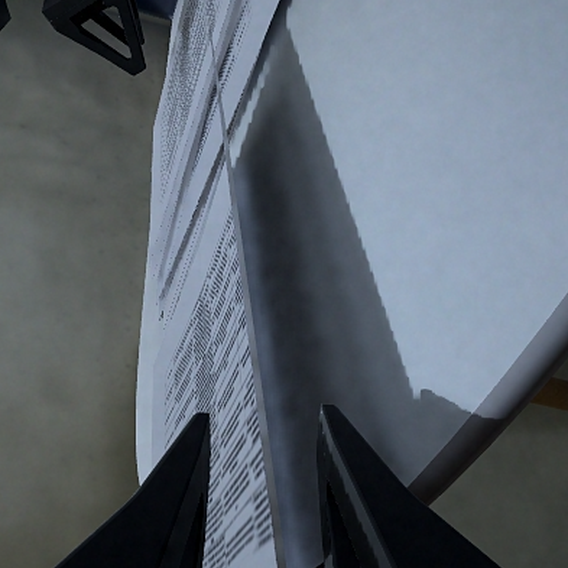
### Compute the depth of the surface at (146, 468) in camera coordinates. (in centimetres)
I'd say 44.4 centimetres.

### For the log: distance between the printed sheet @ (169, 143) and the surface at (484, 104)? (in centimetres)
Roughly 38.9 centimetres.

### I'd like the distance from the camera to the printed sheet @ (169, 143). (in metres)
0.462 metres, roughly.

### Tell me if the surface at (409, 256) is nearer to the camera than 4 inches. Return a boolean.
false

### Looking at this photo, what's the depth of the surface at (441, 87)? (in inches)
Depth: 5.0 inches.

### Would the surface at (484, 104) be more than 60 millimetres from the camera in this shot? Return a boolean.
true

